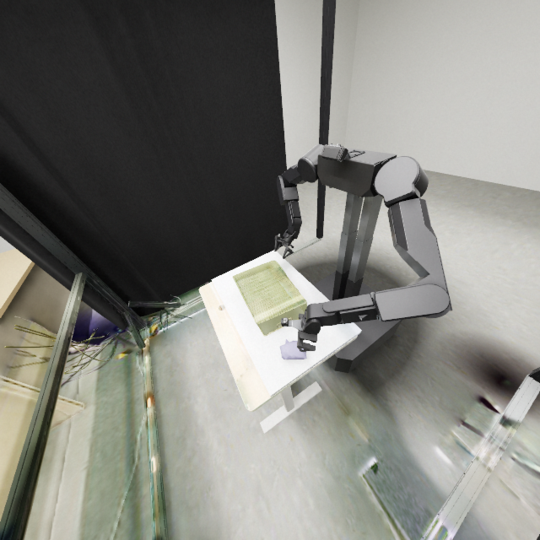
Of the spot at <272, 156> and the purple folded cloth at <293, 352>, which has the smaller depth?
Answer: purple folded cloth at <293, 352>
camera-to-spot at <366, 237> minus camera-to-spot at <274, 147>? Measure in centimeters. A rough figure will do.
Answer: -79
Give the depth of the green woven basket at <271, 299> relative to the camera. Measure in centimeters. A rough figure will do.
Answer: 97
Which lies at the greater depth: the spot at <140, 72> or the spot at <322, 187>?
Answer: spot at <322, 187>
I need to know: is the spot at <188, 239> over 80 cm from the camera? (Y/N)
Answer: Y
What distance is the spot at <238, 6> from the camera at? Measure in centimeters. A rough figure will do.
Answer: 118
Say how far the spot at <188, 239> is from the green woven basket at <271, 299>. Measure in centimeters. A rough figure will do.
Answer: 120
